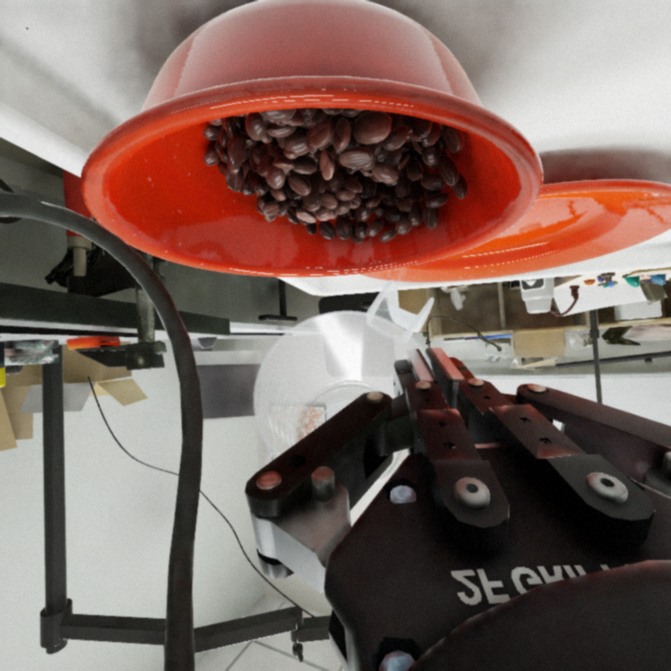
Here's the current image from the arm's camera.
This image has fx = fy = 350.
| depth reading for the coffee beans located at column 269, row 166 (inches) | 5.3 |
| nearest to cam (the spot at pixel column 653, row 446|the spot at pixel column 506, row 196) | spot at pixel column 653, row 446 |
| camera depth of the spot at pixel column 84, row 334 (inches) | 12.7 |
